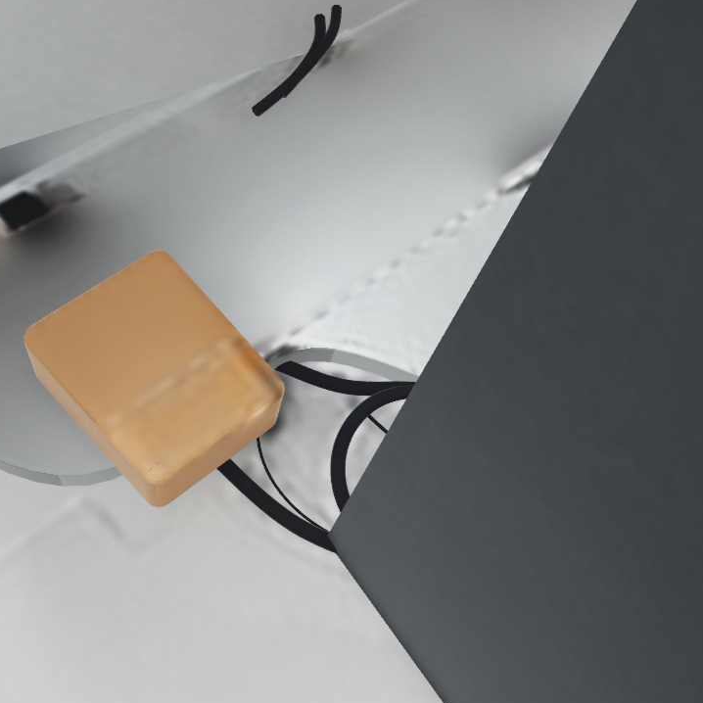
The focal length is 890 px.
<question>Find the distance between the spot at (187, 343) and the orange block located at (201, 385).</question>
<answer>1.0 inches</answer>
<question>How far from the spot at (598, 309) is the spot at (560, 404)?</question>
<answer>1.6 inches</answer>
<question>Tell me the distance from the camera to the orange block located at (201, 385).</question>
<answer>17.7 inches</answer>
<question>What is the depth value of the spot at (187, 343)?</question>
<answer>18.0 inches</answer>
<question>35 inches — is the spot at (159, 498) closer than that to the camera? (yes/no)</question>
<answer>Yes</answer>
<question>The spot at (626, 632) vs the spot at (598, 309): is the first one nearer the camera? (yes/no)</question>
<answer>No</answer>
